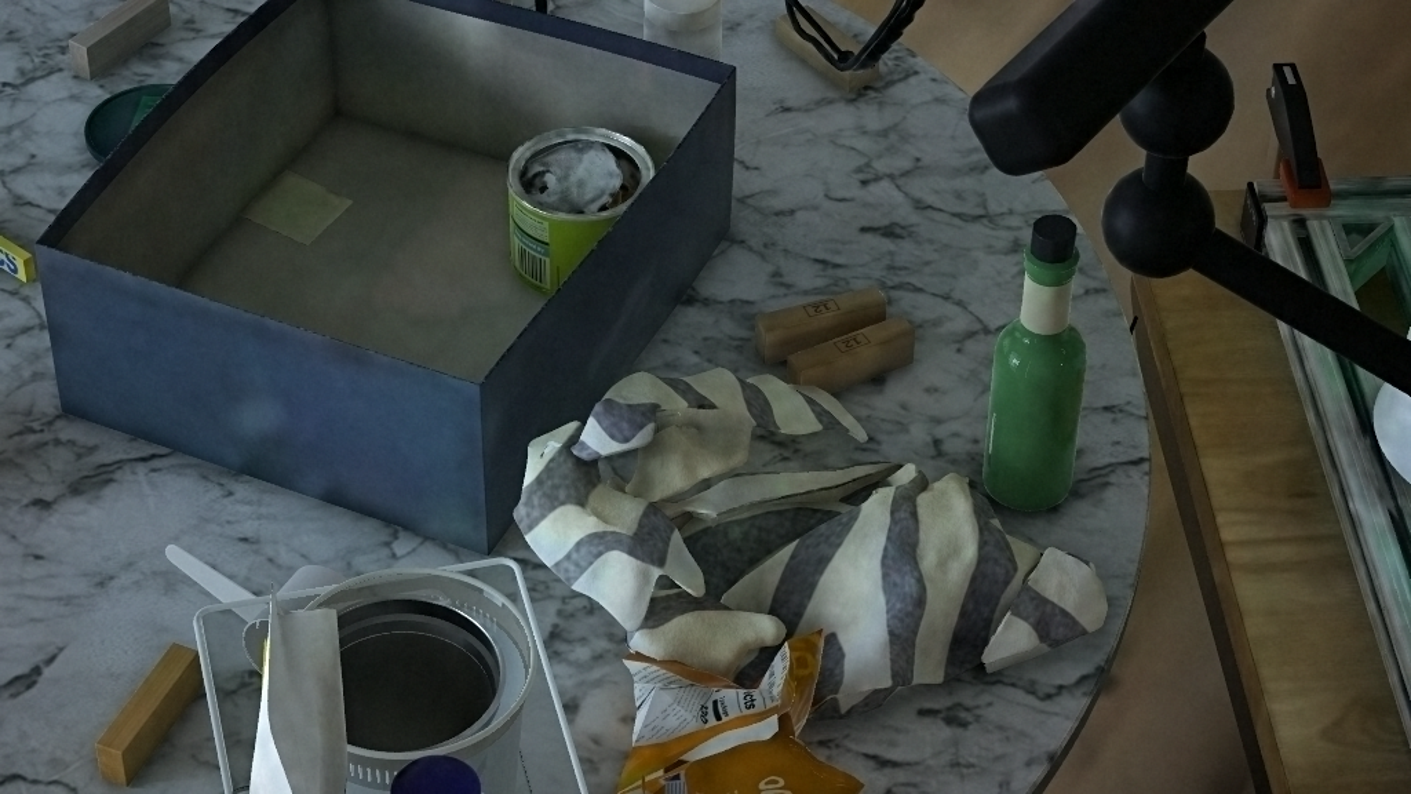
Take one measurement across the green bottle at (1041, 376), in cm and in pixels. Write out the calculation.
Actual span ~ 4.7 cm
Edges: (992, 372), (1084, 381)
Span in pixels = sqrt((1084 - 992)**2 + (381 - 372)**2) = 92 px
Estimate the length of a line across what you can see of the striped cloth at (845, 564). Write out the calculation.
Actual span ~ 28.5 cm
Edges: (529, 446), (1059, 645)
Span in pixels = sqrt((1059 - 529)**2 + (645 - 446)**2) = 566 px
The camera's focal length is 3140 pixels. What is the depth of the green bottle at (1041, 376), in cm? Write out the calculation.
Depth = focal length * actual span / span in pixels = 3140 * 4.7 / 92 = 160.4 cm
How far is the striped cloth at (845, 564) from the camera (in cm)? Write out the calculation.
Depth = focal length * actual span / span in pixels = 3140 * 28.5 / 566 = 158.1 cm
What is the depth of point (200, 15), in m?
1.999
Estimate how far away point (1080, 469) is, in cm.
169.7
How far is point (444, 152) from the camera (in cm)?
189.3
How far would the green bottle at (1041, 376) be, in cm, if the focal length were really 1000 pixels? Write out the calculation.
Depth = focal length * actual span / span in pixels = 1000 * 4.7 / 92 = 51.1 cm
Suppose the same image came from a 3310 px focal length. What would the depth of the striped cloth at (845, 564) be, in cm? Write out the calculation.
Depth = focal length * actual span / span in pixels = 3310 * 28.5 / 566 = 166.7 cm
